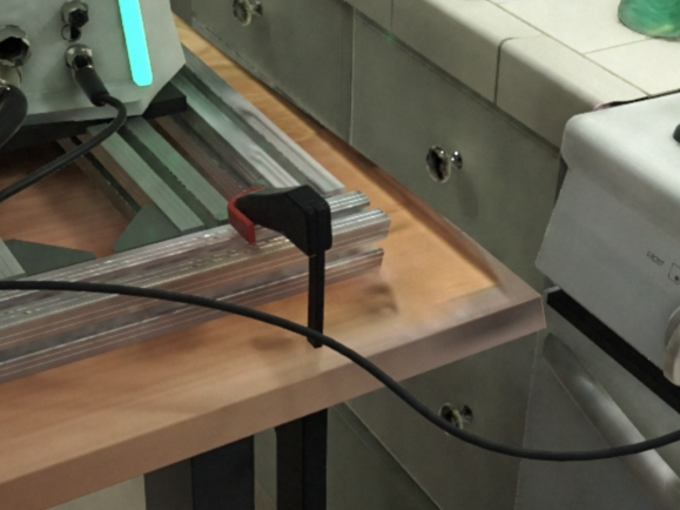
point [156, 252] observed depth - 714 mm
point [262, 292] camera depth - 734 mm
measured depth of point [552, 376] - 914 mm
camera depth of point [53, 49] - 824 mm
